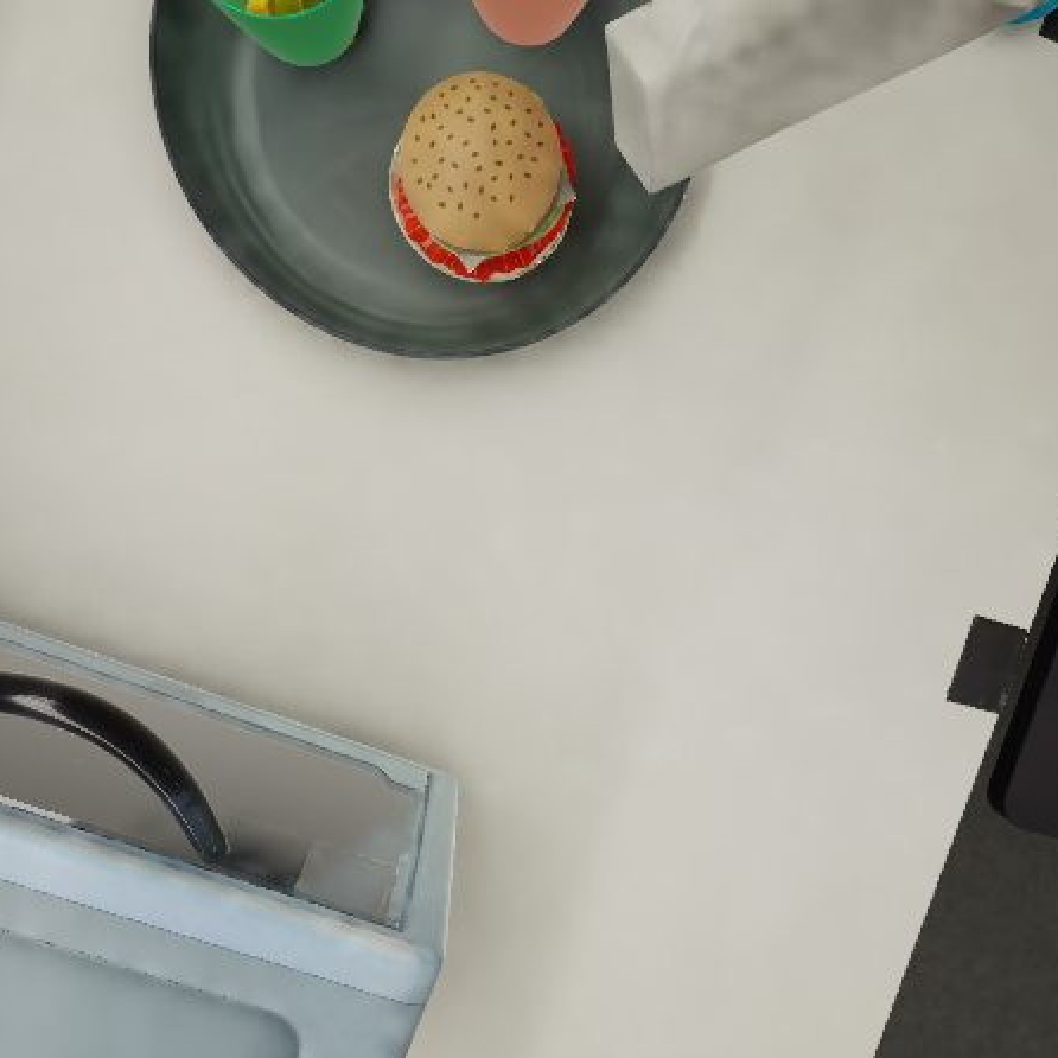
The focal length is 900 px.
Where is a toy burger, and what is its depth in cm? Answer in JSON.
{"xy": [506, 209], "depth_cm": 35.9}
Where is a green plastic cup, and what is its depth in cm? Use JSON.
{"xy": [316, 27], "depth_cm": 36.9}
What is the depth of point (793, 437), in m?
0.475
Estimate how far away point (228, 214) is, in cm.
42.3
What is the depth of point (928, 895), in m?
0.510
